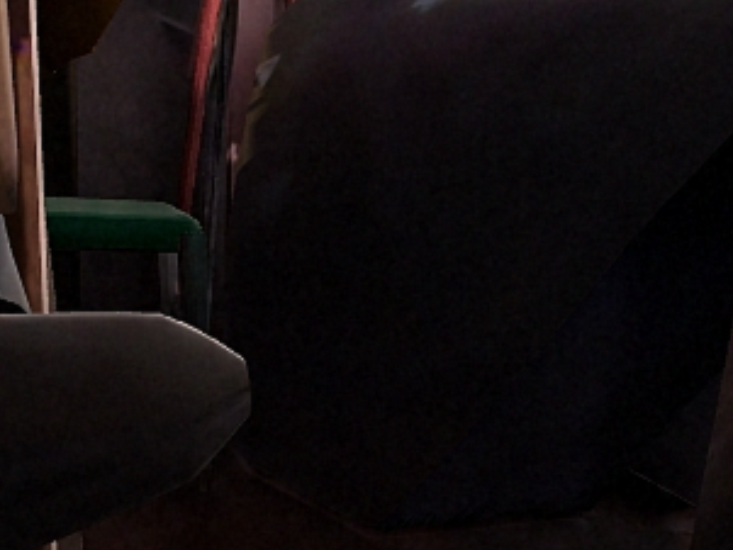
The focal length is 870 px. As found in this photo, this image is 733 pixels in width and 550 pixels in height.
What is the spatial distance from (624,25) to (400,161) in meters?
0.396

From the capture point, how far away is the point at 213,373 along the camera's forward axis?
0.592ft

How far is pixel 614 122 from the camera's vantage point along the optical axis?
917 mm

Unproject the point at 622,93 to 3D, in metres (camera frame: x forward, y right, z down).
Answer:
(0.914, 0.259, -0.180)

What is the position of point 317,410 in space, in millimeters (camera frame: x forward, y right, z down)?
(1370, -78, 218)

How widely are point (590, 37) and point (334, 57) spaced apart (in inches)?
24.04

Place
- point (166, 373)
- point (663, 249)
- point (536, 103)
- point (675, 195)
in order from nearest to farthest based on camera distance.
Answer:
point (166, 373) → point (675, 195) → point (663, 249) → point (536, 103)

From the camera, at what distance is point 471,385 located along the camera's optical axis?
109.6 cm

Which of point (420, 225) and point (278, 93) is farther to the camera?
point (278, 93)

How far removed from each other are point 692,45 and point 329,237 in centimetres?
67.4

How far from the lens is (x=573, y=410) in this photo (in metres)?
1.121

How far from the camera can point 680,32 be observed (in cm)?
85.7

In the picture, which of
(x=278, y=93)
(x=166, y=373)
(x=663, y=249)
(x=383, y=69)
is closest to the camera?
(x=166, y=373)

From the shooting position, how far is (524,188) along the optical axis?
1044 millimetres

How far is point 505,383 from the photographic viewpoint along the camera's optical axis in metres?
1.043

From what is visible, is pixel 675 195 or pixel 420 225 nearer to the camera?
pixel 675 195

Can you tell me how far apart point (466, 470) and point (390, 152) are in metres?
0.467

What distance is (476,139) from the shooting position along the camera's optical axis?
113.0cm

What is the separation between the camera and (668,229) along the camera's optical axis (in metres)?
0.876

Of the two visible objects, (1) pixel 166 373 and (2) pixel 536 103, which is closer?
(1) pixel 166 373

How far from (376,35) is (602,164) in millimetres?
598

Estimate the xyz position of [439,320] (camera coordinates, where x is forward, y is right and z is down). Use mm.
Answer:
(1172, 99, 63)

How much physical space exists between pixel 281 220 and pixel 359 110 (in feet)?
0.804
